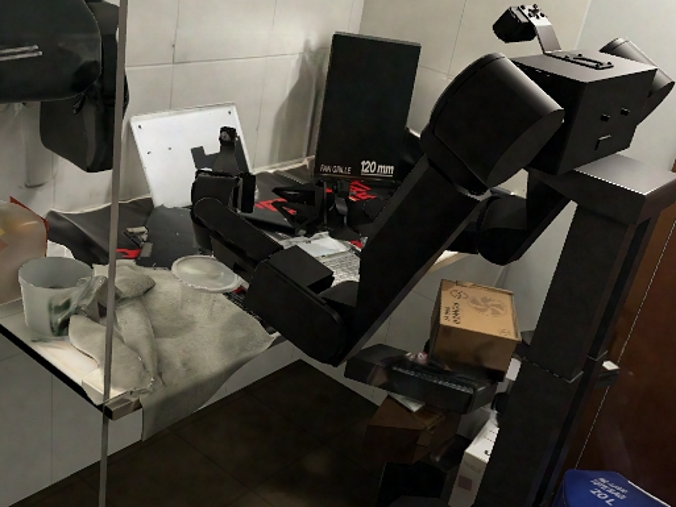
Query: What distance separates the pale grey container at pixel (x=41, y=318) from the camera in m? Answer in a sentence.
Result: I'd say 1.23m.
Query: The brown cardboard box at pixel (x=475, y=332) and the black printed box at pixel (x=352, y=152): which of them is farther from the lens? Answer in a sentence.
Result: It would be the black printed box.
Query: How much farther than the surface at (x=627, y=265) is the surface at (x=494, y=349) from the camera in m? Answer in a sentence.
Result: The surface at (x=494, y=349) sits 0.69m further back.
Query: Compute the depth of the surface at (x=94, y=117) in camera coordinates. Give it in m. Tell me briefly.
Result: Roughly 1.43m.
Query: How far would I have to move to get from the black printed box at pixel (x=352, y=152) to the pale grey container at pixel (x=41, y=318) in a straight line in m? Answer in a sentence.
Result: It's about 1.07m.
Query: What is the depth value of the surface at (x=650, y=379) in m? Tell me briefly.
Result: Maybe 1.97m.
